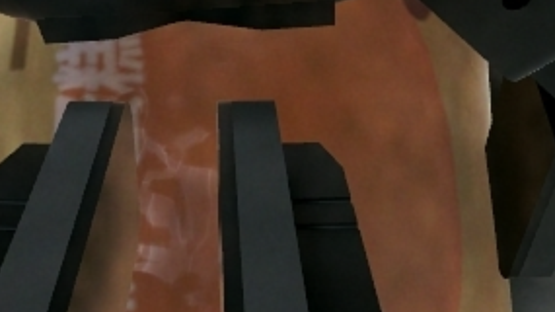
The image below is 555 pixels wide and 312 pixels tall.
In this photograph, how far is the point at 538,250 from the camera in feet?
0.380

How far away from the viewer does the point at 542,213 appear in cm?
10.8

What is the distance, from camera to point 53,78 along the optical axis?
0.121 meters

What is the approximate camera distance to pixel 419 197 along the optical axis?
118 mm

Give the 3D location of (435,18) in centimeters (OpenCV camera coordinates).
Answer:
(2.7, -2.3, 13.1)

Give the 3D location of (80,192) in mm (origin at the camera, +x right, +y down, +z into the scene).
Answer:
(-19, 3, 72)

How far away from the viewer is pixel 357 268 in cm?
7.1

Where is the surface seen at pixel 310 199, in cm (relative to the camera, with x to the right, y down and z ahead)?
(0.3, 0.4, 7.9)

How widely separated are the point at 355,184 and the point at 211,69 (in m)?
0.028

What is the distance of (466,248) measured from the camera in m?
0.122

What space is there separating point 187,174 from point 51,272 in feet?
0.171

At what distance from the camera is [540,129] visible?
0.334ft

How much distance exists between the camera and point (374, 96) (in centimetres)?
12.1

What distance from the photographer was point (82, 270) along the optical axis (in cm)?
6.5

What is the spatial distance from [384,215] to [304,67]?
0.026 meters
